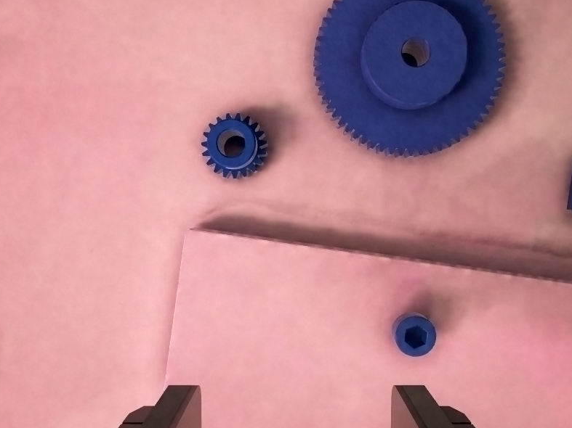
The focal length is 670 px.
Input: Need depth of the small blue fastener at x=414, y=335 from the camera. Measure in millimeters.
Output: That's 204 millimeters.
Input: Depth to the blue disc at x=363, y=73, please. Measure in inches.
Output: 8.4 inches, roughly.
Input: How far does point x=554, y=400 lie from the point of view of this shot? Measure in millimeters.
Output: It's about 212 millimeters away.
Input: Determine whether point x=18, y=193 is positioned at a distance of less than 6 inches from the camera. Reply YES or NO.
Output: NO
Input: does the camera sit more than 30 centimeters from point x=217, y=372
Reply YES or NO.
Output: NO
